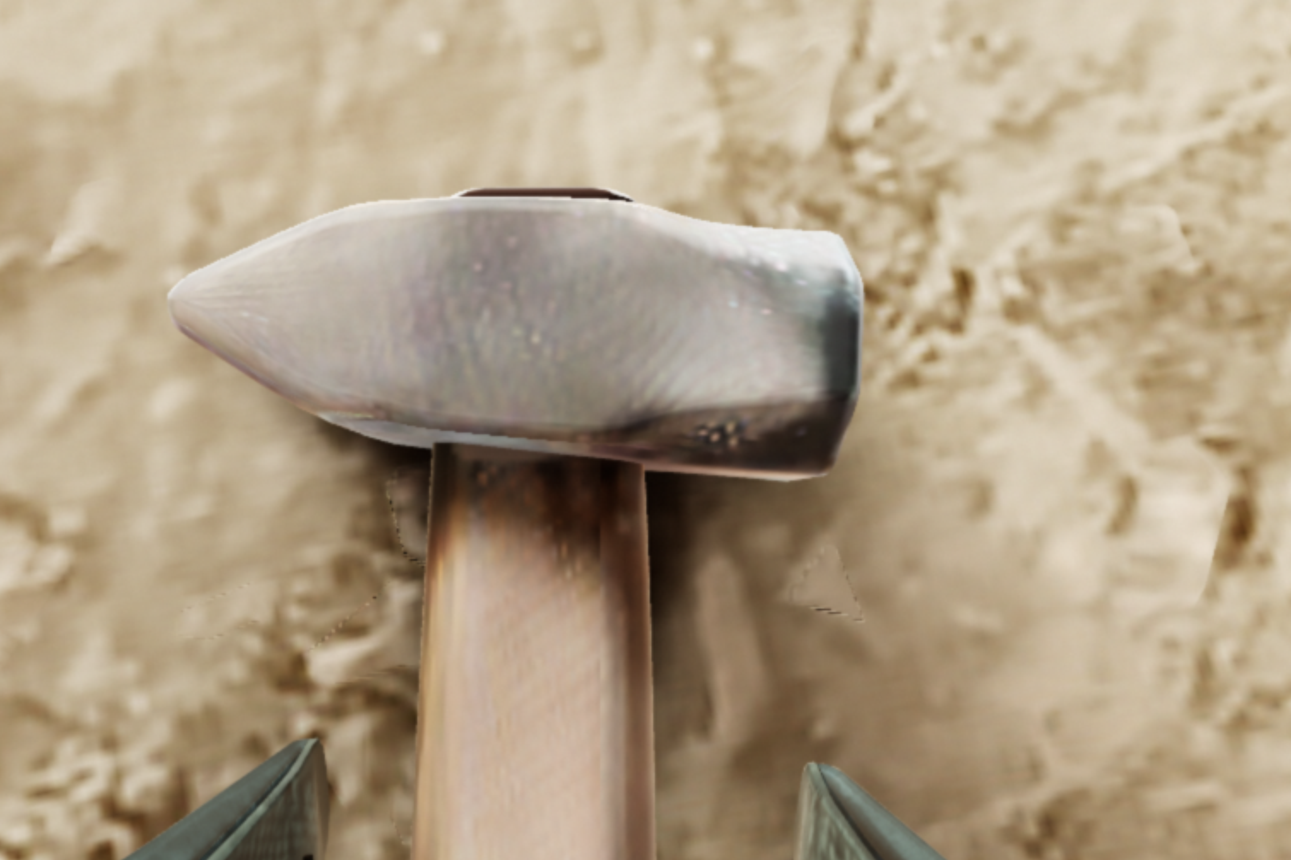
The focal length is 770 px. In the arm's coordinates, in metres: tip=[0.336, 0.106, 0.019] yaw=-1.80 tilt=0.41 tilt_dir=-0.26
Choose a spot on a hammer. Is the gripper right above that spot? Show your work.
Hammer: pixel (609, 294)
Spot straight below the gripper: (552, 779)
Gap right in the picture ~ 0.005 m
Gap up in the picture ~ 0.058 m
Picture right, in the arm's axes = (cos(yaw), sin(yaw)) = (cos(-1.80), sin(-1.80)) = (-0.227, -0.974)
Picture up, in the arm's axes = (-sin(yaw), cos(yaw)) = (0.974, -0.227)
Move = gap right * picture right + gap up * picture up = 0.005 * (-0.227, -0.974) + 0.058 * (0.974, -0.227) = (0.055, -0.018) m
New position = tip + move = (0.336, 0.106) + (0.055, -0.018) = (0.391, 0.088) m
Length of the move = sqrt(0.055**2 + (-0.018)**2) = 0.058 m
Lined up (within 0.02 m)? 0.058 >= 0.02, so no
